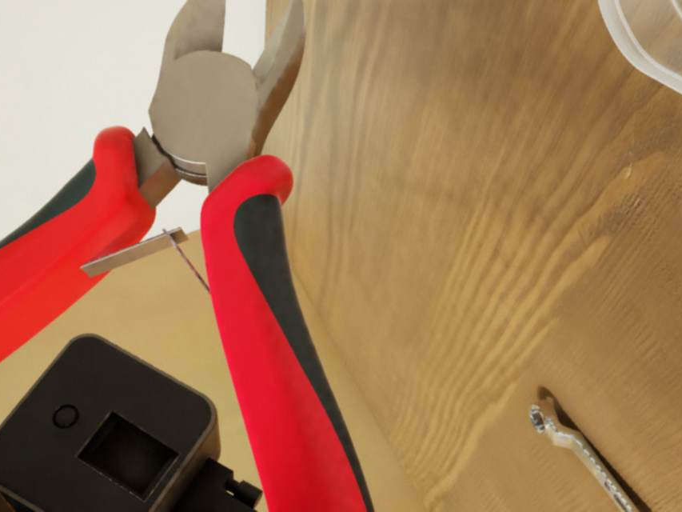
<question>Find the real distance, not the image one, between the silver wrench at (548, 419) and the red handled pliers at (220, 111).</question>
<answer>about 416 mm</answer>
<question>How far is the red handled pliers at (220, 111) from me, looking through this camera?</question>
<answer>about 118 mm</answer>
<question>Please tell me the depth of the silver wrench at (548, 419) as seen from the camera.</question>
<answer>about 499 mm</answer>
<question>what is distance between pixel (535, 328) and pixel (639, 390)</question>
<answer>about 82 mm</answer>
